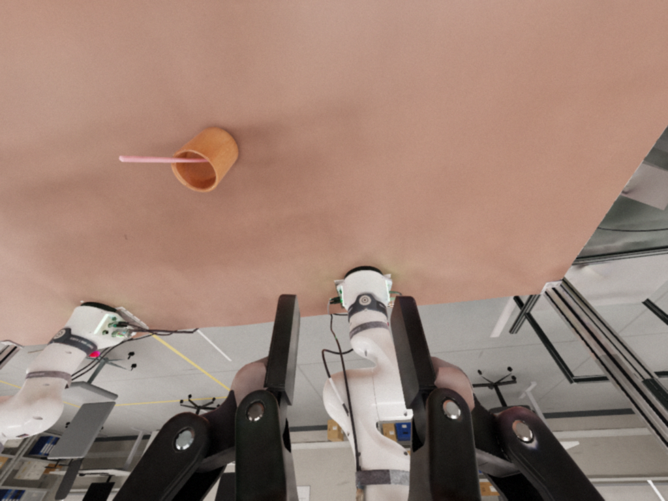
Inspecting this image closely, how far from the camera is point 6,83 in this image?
45.8 cm

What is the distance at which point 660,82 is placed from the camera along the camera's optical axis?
1.509 feet

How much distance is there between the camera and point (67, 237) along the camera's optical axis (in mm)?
714

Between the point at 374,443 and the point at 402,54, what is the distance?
0.724 meters

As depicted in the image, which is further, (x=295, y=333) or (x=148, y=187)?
(x=148, y=187)

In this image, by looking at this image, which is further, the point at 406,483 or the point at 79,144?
the point at 79,144

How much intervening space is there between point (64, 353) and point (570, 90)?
1539 millimetres

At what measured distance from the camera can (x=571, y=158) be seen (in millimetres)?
559

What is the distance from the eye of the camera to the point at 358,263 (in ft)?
2.596

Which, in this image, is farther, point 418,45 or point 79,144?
point 79,144

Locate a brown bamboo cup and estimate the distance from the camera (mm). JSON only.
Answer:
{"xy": [222, 149], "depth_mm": 476}

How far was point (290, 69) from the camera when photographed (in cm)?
44.5

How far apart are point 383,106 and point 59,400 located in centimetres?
120.3

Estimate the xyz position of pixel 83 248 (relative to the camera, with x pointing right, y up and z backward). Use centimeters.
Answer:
(-77.0, 0.7, -74.2)

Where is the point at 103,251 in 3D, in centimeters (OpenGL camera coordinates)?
(-71.7, -0.3, -75.1)

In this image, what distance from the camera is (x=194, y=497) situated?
73mm

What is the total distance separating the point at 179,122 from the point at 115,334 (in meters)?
0.905

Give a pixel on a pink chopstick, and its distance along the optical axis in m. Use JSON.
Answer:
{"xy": [178, 160], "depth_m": 0.424}

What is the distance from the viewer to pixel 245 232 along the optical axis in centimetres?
70.2
